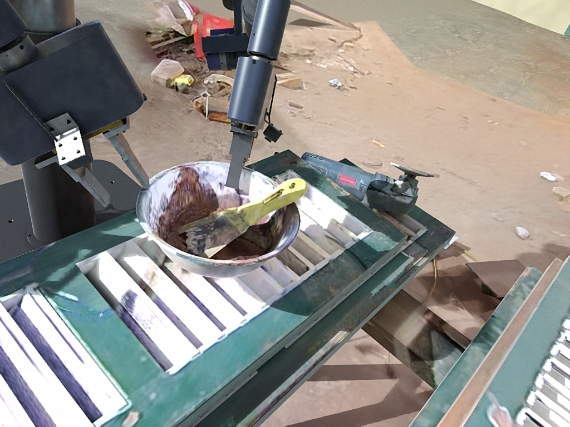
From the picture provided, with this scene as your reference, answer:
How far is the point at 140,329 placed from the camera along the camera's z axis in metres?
0.59

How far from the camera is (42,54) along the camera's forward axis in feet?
1.30

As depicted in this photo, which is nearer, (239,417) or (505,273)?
(239,417)

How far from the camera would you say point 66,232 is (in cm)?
114.7

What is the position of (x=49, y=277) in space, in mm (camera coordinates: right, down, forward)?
(-322, 88, 597)

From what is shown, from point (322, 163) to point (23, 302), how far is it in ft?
2.07

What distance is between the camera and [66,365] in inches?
20.69

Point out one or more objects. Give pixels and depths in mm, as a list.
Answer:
- yellow handled putty knife [236, 222]: 610 mm

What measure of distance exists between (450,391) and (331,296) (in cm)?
25.3

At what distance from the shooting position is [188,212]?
652 mm

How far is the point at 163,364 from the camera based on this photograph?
0.57 meters

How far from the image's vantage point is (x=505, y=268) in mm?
2003

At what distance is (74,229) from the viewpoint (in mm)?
1156

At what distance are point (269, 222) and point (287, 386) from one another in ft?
0.77

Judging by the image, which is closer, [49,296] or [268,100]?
[49,296]

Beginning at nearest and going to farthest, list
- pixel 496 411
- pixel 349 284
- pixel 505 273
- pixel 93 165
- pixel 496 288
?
1. pixel 496 411
2. pixel 349 284
3. pixel 93 165
4. pixel 496 288
5. pixel 505 273

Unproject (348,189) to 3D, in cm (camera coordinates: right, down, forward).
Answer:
(14.0, -5.2, 96.6)

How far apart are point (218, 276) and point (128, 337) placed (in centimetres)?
14.2
